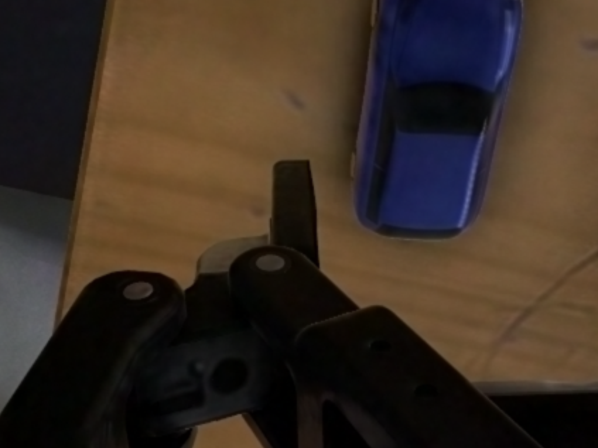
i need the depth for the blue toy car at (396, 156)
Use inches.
It's 7.7 inches away.
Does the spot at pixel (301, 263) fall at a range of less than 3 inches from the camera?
no
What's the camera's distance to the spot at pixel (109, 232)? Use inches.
Roughly 9.2 inches from the viewpoint.
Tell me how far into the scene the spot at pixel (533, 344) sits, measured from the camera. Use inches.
The depth is 10.4 inches.
